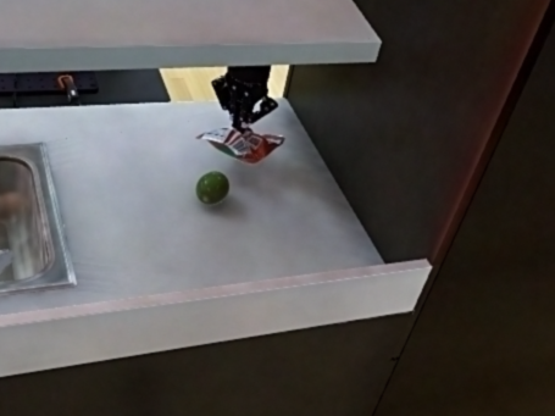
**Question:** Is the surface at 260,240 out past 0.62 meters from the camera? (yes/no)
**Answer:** Yes.

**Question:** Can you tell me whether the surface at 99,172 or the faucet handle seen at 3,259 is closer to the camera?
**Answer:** The faucet handle seen at 3,259.

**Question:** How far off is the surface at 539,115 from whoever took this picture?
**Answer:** 1.03 meters.

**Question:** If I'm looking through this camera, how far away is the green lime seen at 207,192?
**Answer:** 1.32 meters.

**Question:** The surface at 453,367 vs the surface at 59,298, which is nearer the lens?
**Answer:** The surface at 59,298.

